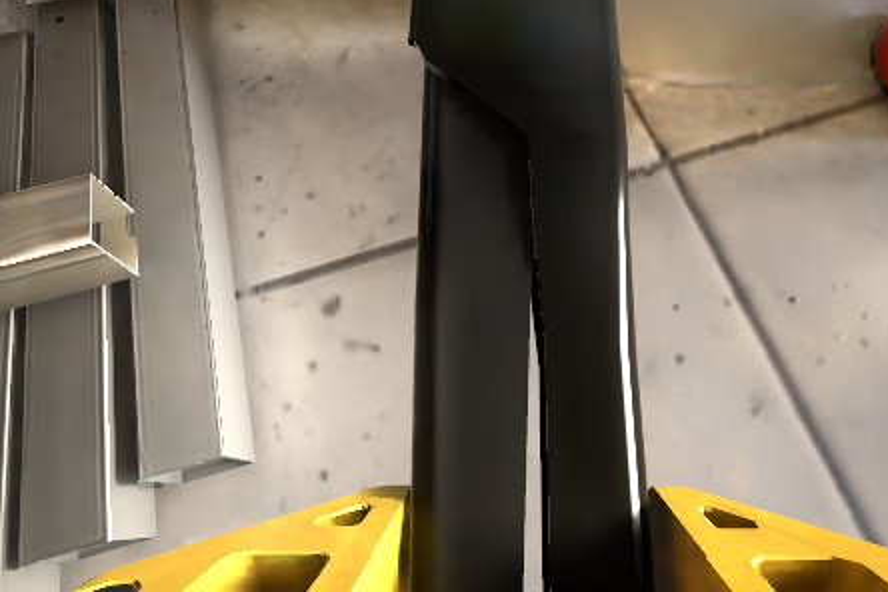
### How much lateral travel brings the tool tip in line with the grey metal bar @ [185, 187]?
left 0.110 m

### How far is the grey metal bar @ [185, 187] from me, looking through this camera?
0.189 m

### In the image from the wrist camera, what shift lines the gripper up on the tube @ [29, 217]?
left 0.137 m and up 0.018 m

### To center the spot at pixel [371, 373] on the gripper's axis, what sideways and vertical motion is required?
left 0.049 m and down 0.038 m

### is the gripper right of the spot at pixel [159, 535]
yep

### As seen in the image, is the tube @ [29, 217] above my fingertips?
yep

